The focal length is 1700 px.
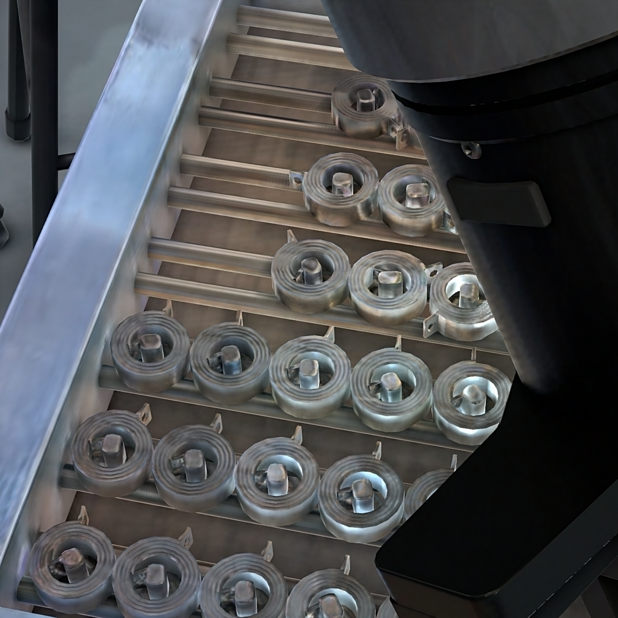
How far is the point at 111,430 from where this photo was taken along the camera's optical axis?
443 millimetres

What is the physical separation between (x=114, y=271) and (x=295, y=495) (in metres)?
0.08

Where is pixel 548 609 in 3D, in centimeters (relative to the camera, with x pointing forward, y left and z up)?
(24.1, -3.4, -4.3)

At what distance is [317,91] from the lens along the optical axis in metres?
0.53

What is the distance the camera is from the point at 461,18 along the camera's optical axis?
0.22 m

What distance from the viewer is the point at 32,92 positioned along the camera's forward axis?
1251mm

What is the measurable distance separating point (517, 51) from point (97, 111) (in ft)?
0.97

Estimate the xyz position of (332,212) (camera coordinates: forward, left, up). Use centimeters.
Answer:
(48.8, -0.7, 2.8)

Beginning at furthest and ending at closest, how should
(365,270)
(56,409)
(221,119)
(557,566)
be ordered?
(221,119) > (365,270) > (56,409) > (557,566)

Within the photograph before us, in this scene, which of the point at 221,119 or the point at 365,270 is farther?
the point at 221,119

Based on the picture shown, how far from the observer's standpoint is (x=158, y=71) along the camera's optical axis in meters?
0.51

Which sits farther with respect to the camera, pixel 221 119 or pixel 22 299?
pixel 221 119

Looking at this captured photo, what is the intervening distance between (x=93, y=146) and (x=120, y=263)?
44mm

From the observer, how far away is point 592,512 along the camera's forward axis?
0.779 feet

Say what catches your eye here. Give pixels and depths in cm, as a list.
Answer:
- silver metal spiral spring (258, 479): 43.3 cm

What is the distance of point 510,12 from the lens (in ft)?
0.71

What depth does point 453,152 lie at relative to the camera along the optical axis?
0.24 m

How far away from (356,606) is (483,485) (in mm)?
163
